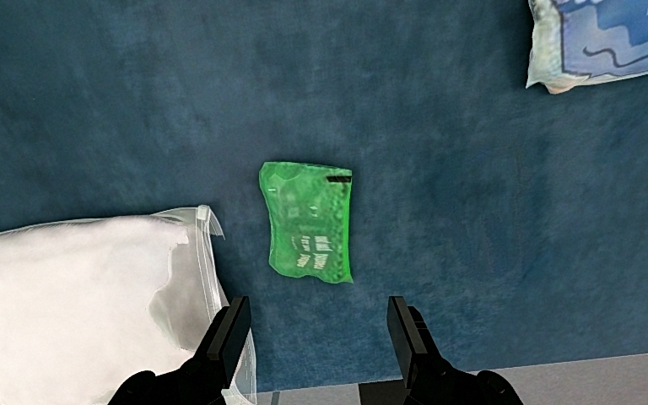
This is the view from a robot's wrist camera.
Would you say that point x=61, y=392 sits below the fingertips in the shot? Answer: yes
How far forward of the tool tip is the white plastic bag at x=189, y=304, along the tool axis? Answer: 1.0in
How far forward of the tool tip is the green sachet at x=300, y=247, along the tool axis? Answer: 1.9in
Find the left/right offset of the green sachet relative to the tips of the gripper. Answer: 0.6in left
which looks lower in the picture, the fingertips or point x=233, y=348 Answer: point x=233, y=348
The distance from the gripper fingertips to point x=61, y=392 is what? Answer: 9.7in
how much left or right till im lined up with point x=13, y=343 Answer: 9.2in left
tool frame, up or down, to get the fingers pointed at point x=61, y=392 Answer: down
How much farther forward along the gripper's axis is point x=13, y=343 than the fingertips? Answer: 0.9in
